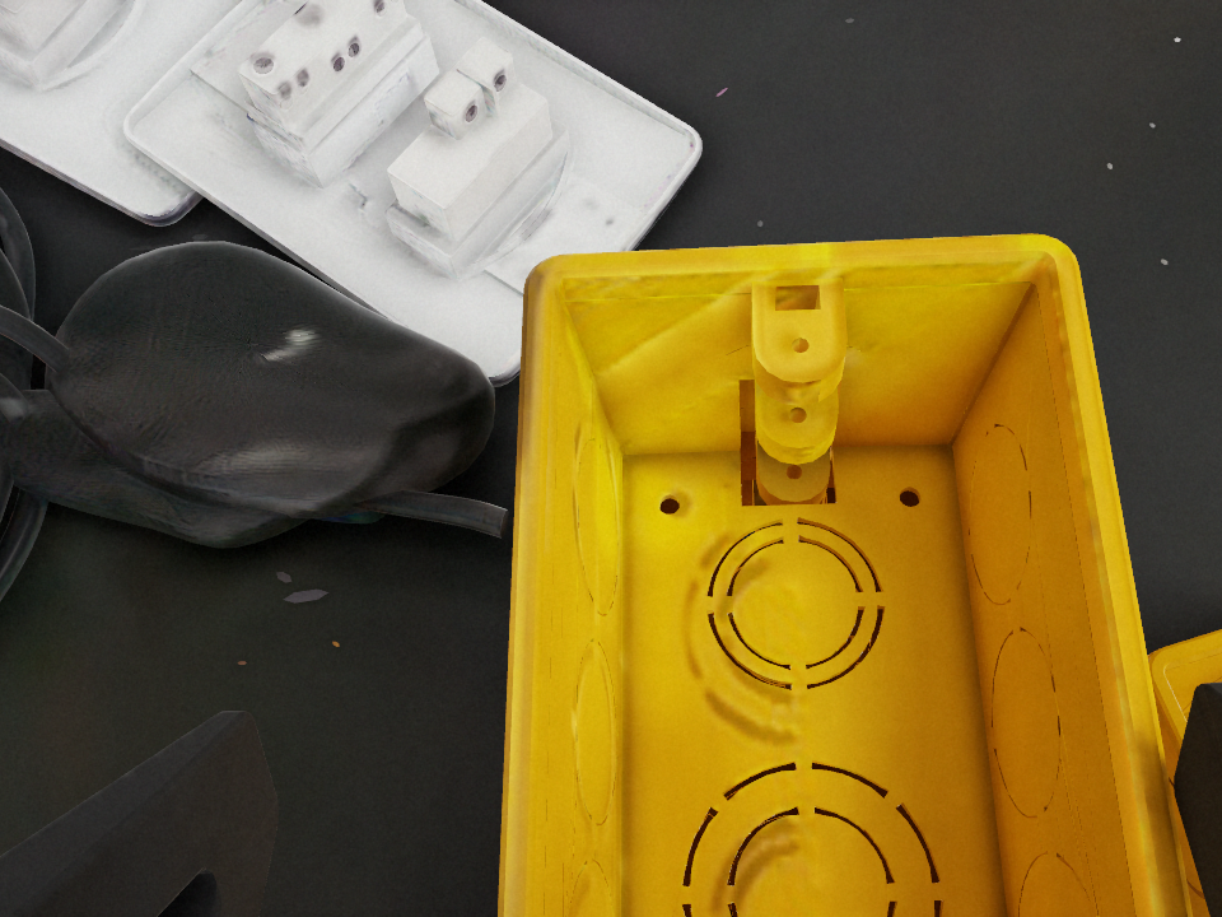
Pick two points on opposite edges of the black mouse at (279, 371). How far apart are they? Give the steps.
Physical size ~ 5.2 cm
Edges: (213, 499), (325, 284)
Apparent size = sqrt((325 - 213)**2 + (499 - 284)**2) = 242 px
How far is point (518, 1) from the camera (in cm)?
30.3
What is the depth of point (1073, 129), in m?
0.278
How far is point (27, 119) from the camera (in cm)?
28.0
